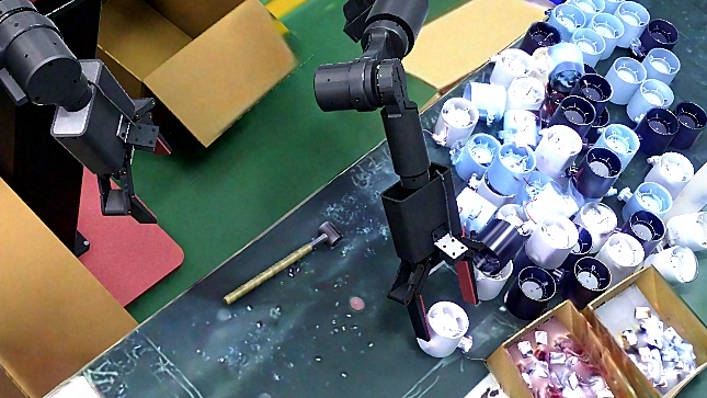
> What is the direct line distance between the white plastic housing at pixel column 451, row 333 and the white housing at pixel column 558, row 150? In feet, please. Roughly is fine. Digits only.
1
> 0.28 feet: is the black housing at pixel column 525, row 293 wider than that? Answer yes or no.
no
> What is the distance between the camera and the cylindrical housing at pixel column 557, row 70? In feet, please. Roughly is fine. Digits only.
6
